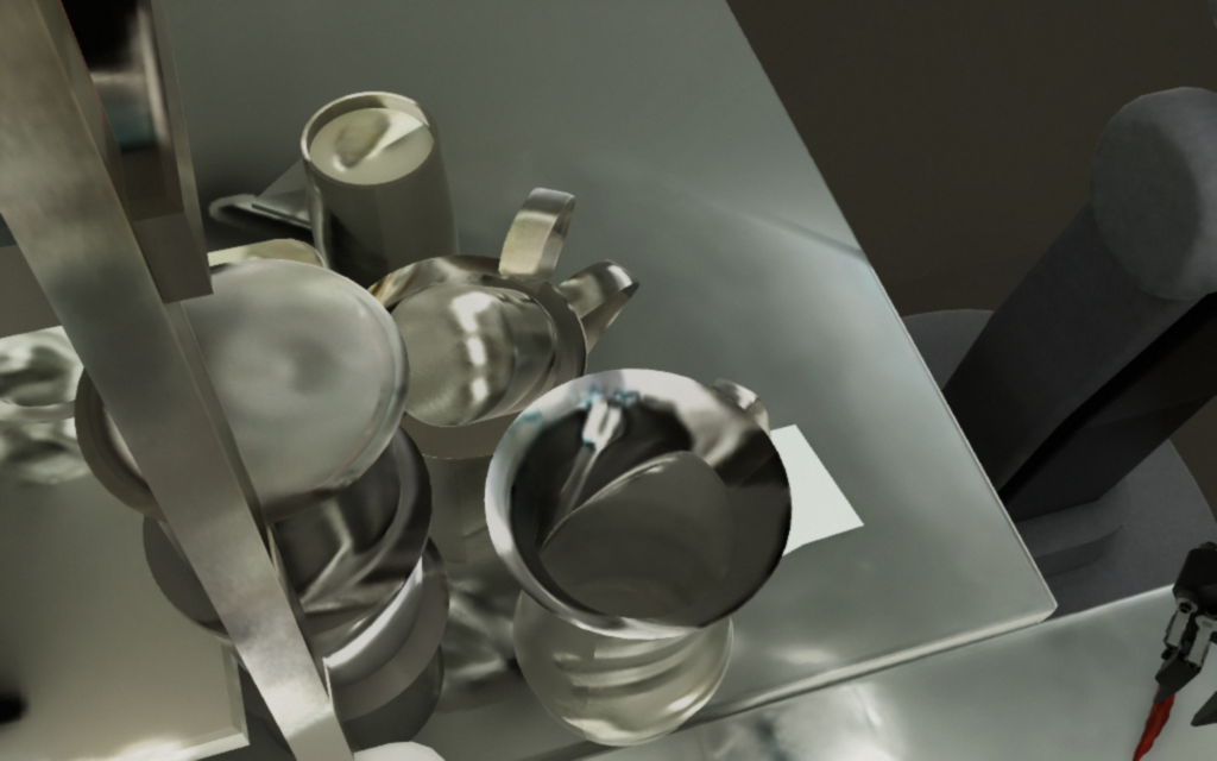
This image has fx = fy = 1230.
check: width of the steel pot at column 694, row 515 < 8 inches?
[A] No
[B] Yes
B
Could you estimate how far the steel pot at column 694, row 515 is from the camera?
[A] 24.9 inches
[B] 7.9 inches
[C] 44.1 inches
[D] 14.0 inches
A
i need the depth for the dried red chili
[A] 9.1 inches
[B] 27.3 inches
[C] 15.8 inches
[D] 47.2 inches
B
